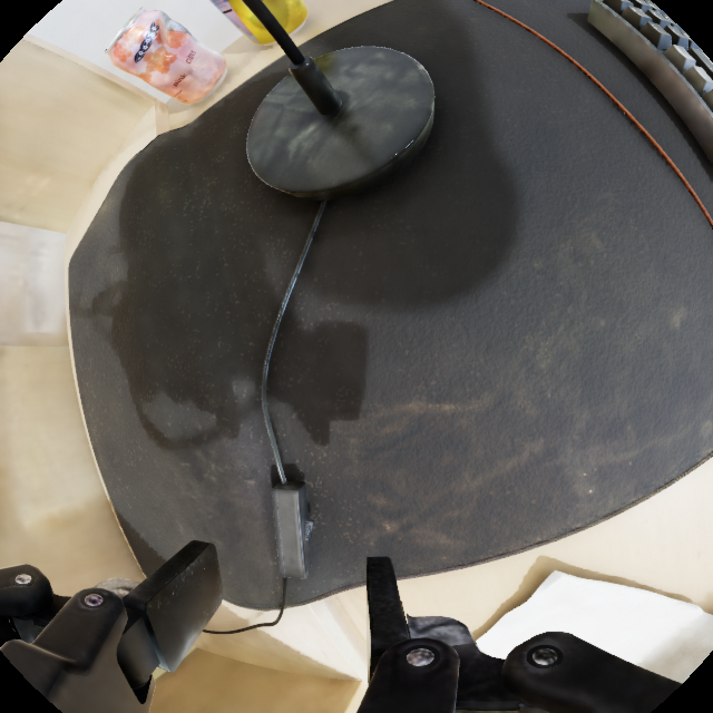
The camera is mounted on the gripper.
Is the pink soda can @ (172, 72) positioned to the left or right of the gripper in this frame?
Left.
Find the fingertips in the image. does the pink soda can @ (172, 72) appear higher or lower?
Higher.
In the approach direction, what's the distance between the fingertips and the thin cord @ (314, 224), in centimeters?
7.2 centimeters.
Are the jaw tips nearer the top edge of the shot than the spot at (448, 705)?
Yes.
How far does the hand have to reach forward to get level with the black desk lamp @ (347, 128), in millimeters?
40 millimeters.
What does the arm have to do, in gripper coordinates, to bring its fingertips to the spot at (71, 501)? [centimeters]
28.0 centimeters to the left / 6.9 centimeters down / 14.8 centimeters forward.
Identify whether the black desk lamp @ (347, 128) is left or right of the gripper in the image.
Right.
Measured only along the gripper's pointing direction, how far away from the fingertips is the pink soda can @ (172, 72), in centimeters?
4.8 centimeters.
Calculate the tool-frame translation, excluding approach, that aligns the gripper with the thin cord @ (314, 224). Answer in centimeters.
0.4 centimeters to the left / 15.0 centimeters up.
